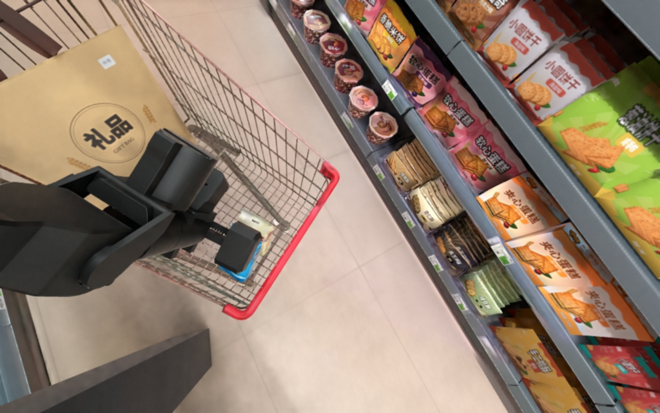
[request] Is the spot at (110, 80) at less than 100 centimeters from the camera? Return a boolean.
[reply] true
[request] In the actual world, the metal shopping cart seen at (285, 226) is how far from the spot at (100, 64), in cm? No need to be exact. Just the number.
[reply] 76
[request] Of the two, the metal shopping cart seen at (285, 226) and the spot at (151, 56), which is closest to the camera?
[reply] spot at (151, 56)
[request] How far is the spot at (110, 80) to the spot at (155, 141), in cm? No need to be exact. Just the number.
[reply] 56
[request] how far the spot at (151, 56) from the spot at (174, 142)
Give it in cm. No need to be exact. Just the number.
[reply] 70
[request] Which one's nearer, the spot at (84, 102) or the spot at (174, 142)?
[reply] spot at (174, 142)
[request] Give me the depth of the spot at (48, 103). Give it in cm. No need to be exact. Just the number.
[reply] 52
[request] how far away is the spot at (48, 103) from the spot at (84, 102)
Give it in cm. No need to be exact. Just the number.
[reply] 6
